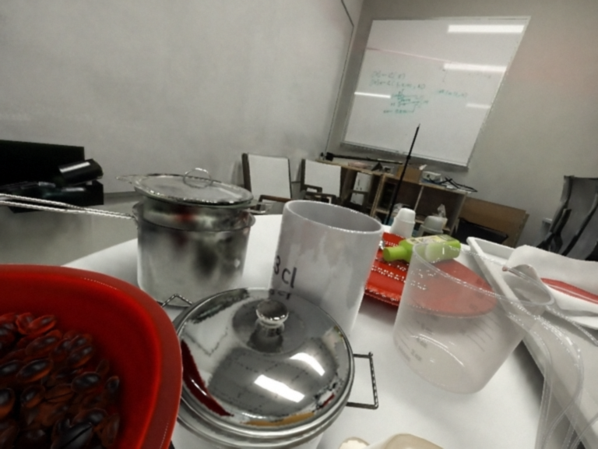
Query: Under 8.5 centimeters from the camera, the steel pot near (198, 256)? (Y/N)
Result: N.
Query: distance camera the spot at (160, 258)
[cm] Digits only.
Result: 18.3
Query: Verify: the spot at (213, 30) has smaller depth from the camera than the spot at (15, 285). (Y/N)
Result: N.
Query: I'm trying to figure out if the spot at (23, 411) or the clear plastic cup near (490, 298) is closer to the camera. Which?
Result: spot at (23, 411)
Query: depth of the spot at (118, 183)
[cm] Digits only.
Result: 93.3
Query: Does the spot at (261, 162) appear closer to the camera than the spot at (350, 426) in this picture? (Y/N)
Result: N.
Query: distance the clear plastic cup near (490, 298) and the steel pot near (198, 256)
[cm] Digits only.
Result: 19.0
